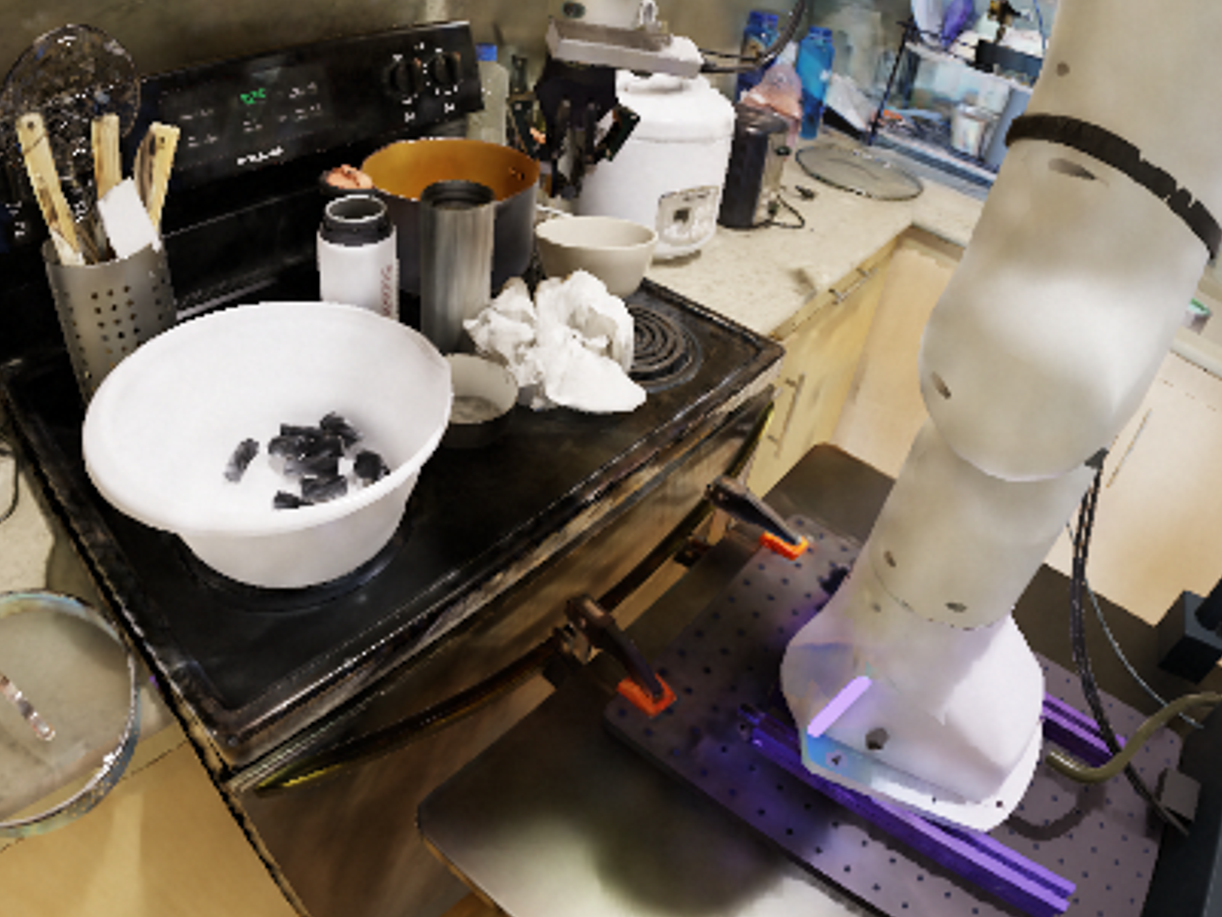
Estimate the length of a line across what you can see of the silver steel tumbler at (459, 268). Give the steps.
Real span ≈ 7.2 cm
Endpoints: (420, 268), (489, 268)
Span in pixels = 489 − 420 = 69 px
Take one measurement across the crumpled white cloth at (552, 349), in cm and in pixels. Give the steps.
Real span ≈ 13.1 cm
Endpoints: (546, 280), (558, 404)
Span in pixels = √((558 − 546)² + (404 − 280)²) = 125 px
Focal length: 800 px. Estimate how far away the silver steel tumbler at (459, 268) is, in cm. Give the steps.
Depth = focal length × real span / span in pixels = 800 × 7.2 / 69 = 83.5 cm
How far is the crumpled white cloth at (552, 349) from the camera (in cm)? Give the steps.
Depth = focal length × real span / span in pixels = 800 × 13.1 / 125 = 83.8 cm
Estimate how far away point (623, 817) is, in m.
0.484
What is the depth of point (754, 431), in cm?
91.8
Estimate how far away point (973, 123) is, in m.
1.688
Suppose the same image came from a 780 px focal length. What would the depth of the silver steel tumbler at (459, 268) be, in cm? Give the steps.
Depth = focal length × real span / span in pixels = 780 × 7.2 / 69 = 81.4 cm
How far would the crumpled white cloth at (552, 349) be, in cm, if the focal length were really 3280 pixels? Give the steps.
Depth = focal length × real span / span in pixels = 3280 × 13.1 / 125 = 343.7 cm
